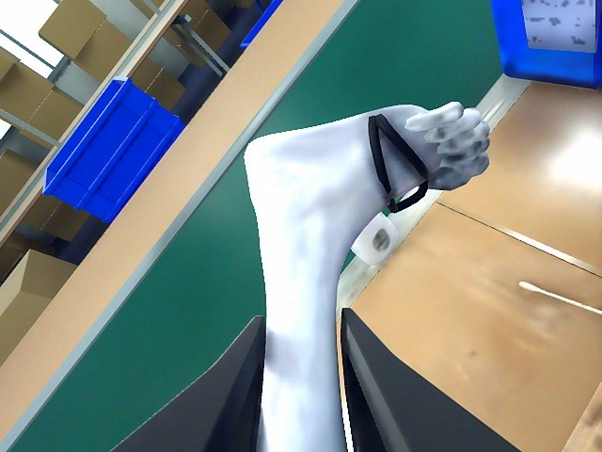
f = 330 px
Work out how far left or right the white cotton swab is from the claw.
right by 188 mm
